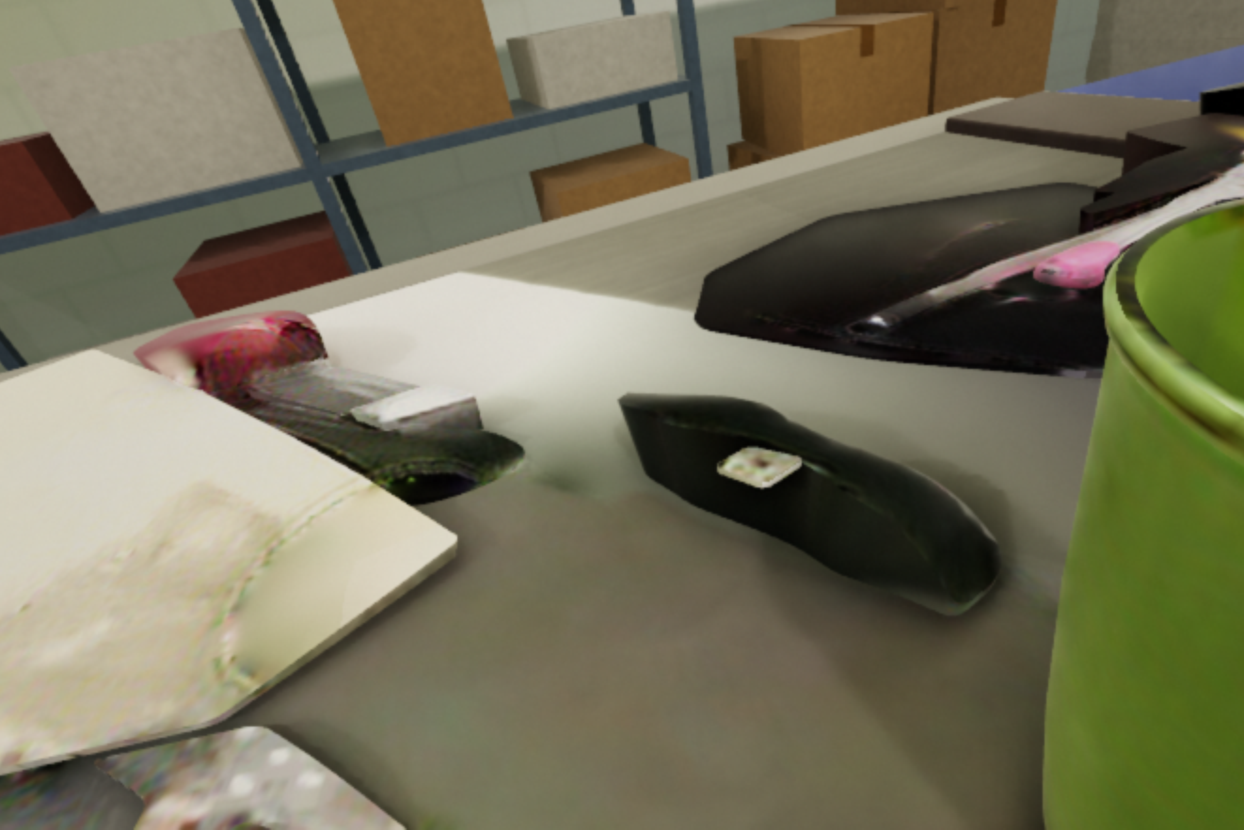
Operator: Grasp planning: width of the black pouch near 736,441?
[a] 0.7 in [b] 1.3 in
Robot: [b]
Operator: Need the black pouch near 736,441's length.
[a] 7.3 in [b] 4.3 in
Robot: [b]
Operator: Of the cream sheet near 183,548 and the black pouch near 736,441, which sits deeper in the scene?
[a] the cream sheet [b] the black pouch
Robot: [a]
